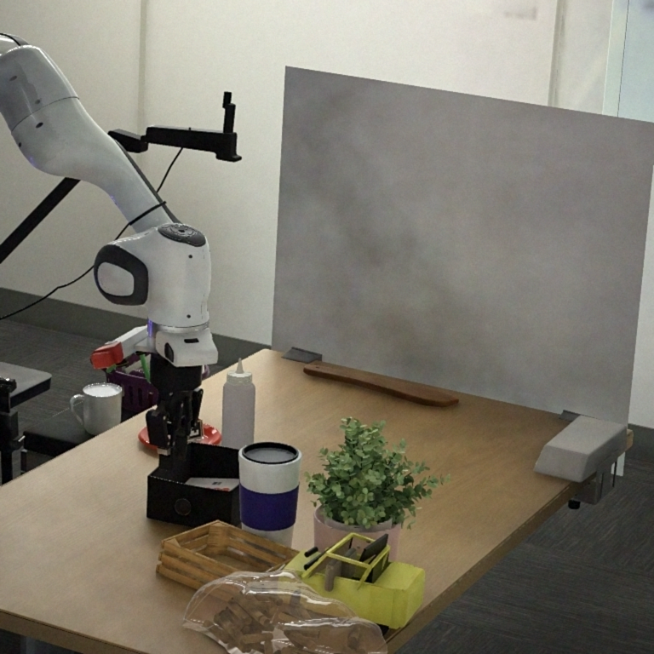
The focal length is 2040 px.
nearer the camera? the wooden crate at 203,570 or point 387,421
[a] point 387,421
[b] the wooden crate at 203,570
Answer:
[b]
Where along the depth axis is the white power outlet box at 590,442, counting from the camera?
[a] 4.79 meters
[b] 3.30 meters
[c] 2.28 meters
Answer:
[b]
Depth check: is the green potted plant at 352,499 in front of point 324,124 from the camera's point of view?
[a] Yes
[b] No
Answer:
[a]
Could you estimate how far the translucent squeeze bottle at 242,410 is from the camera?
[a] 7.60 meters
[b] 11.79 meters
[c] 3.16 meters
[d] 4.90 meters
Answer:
[c]
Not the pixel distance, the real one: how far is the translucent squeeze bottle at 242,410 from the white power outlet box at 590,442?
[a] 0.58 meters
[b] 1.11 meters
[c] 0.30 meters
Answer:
[a]
